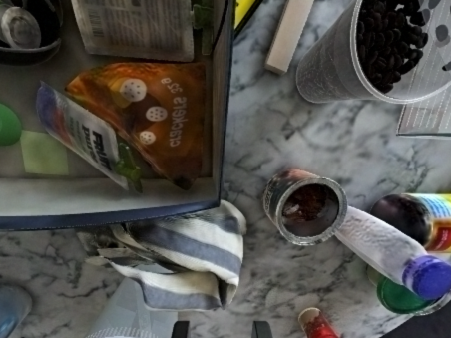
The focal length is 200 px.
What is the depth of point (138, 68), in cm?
17.9
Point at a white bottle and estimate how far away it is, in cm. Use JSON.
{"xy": [389, 247], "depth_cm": 20.9}
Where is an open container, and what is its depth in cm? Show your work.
Position in the image: (324, 231)
Edge pixels: (291, 243), (314, 174)
Span in the image = √((314 − 291)² + (243 − 174)²) = 73 px
Real span ≈ 8.6 cm
Distance from the camera = focal length × real span ÷ span in the image = 200 × 8.6 ÷ 73 = 23.6 cm
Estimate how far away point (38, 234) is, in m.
0.288
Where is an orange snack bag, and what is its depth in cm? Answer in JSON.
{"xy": [162, 116], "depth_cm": 18.7}
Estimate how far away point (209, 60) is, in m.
0.234
